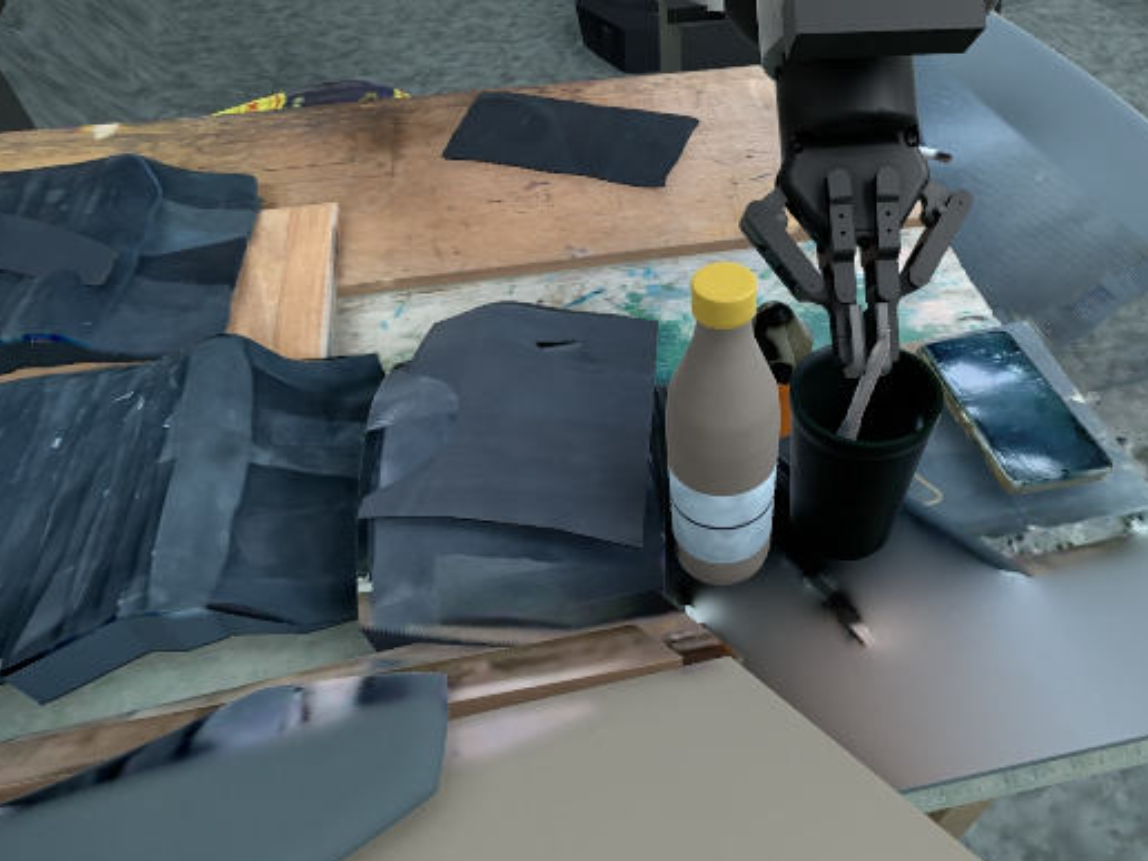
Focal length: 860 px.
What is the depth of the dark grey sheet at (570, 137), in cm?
89.9
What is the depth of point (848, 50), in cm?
41.0
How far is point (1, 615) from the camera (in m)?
0.476
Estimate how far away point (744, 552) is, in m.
0.520
